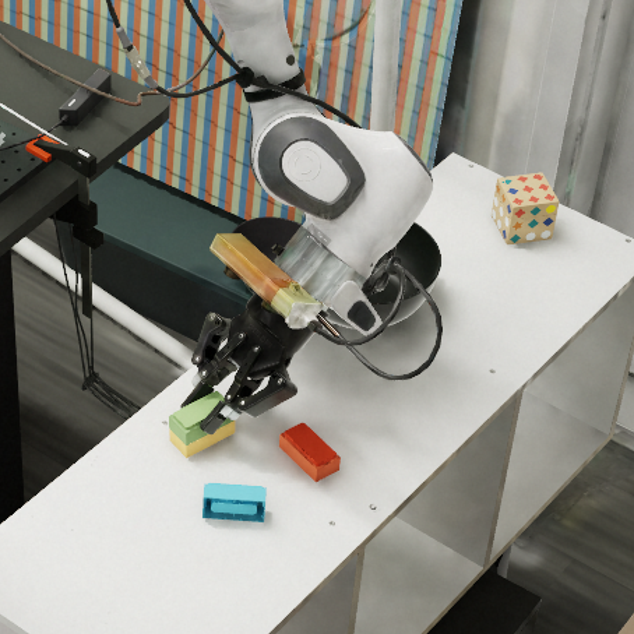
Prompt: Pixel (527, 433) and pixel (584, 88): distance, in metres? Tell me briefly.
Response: I get 0.66 m.

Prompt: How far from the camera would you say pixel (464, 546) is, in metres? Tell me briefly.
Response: I'd say 2.34 m.

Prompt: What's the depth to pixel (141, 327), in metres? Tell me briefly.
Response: Looks like 3.37 m.

